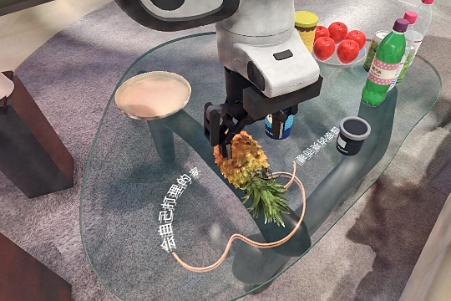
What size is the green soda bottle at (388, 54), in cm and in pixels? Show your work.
Real size ≈ 22.6 cm
Edges: (367, 104), (404, 19)
Apparent size = √((404 - 367)² + (104 - 19)²) = 93 px
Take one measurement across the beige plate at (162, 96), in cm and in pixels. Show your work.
Real size ≈ 19.7 cm
Edges: (114, 100), (191, 91)
Apparent size = √((191 - 114)² + (100 - 91)²) = 78 px
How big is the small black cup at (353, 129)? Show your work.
Real size ≈ 9.2 cm
Edges: (342, 153), (359, 117)
Apparent size = √((359 - 342)² + (153 - 117)²) = 40 px
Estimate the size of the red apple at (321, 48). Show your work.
Real size ≈ 6.6 cm
Edges: (313, 48), (334, 48)
Apparent size = 334 - 313 = 21 px
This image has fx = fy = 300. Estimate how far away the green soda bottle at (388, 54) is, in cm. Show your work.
Depth = focal length · real size / apparent size = 300 · 22.6 / 93 = 72.9 cm
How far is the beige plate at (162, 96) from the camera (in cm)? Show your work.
Depth = focal length · real size / apparent size = 300 · 19.7 / 78 = 75.8 cm
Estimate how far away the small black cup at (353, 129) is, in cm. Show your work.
Depth = focal length · real size / apparent size = 300 · 9.2 / 40 = 69.0 cm
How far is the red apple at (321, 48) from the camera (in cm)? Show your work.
Depth = focal length · real size / apparent size = 300 · 6.6 / 21 = 94.3 cm
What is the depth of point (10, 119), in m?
0.81
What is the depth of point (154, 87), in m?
0.84
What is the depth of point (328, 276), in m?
0.89
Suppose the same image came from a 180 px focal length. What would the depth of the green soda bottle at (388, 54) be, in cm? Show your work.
Depth = focal length · real size / apparent size = 180 · 22.6 / 93 = 43.7 cm
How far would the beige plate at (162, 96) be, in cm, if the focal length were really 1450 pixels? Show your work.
Depth = focal length · real size / apparent size = 1450 · 19.7 / 78 = 366.2 cm
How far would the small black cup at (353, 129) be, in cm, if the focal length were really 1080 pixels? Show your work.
Depth = focal length · real size / apparent size = 1080 · 9.2 / 40 = 248.4 cm
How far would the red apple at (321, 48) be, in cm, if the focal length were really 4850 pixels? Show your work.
Depth = focal length · real size / apparent size = 4850 · 6.6 / 21 = 1524.3 cm
